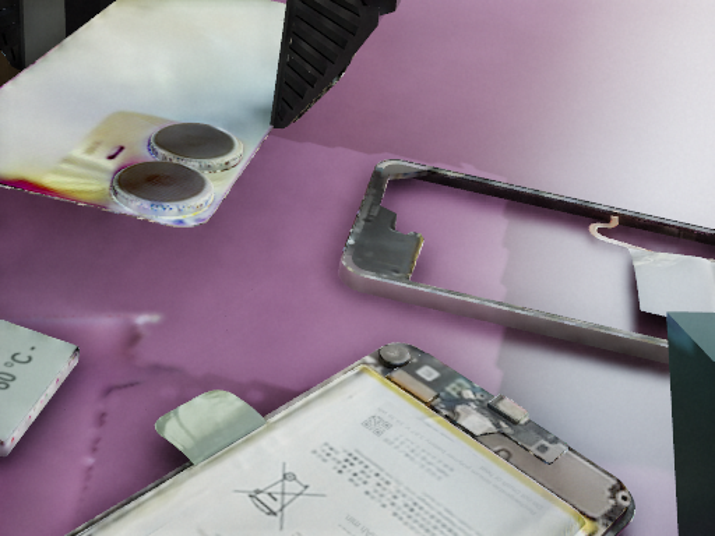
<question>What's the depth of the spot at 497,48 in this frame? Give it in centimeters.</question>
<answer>About 47.1 centimetres.</answer>
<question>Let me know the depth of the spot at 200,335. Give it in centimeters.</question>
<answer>The depth is 26.0 centimetres.</answer>
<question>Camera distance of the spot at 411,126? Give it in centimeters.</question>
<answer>Estimated at 38.5 centimetres.</answer>
